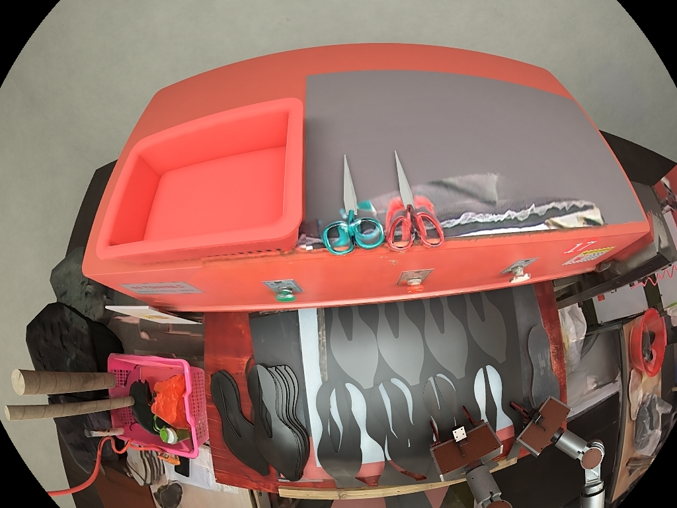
The camera depth at the point at (234, 200) is 0.412 m.
Of the two, the point at (386, 100) and the point at (345, 245), the one nearest the camera is the point at (345, 245).
In the depth comparison of the red basket at (258, 187) and the large dark grey sheet at (379, 339), the closer one is the red basket.
The straight-line distance between the red basket at (258, 187) and the point at (234, 200) is 0.046 m.
The image puts the point at (462, 86) at a depth of 0.511 m.
The distance from the camera to the point at (95, 256) is 0.405 m.
The camera depth at the point at (322, 88) is 0.519 m.
